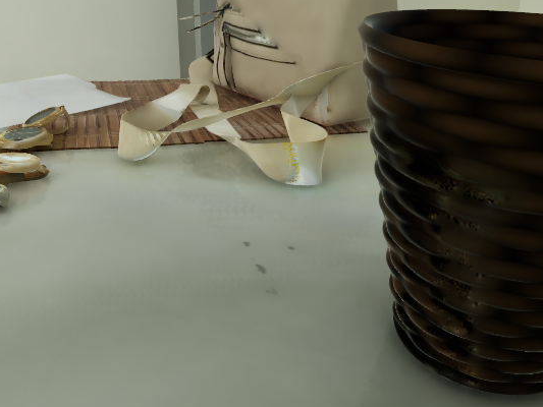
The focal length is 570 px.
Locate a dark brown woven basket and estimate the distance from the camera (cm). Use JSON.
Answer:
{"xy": [497, 157], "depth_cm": 21.6}

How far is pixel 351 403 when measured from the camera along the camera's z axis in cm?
28.6

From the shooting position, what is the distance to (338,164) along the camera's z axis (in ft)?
1.96

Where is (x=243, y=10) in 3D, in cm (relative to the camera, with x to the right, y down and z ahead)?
(-3.7, -26.1, 77.2)

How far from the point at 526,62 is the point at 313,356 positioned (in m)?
0.20

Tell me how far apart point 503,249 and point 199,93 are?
23.72 inches

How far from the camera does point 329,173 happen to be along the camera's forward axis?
1.878ft

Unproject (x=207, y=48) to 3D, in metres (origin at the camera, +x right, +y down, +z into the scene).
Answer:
(-0.257, -0.626, 2.305)

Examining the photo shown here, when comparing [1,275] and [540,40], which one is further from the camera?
[1,275]

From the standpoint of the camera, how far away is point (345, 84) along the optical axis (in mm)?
685

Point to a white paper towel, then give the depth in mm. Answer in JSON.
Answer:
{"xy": [82, 97], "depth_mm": 782}

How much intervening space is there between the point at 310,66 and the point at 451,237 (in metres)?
0.47

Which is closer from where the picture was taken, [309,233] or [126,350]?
[126,350]

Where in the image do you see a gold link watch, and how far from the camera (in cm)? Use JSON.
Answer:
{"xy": [32, 139], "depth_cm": 59.2}

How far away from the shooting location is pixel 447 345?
0.29 metres

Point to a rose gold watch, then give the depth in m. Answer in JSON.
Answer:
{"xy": [9, 169], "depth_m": 0.513}

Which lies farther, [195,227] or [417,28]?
[195,227]

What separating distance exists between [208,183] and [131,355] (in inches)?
9.69

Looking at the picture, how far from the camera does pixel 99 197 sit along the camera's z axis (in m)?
0.51

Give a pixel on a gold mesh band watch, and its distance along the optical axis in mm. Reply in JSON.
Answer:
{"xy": [47, 116], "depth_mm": 631}

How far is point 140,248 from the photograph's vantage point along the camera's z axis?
427 millimetres

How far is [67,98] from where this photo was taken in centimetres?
77.5

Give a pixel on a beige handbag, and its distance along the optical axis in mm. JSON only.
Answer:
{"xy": [280, 46], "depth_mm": 716}
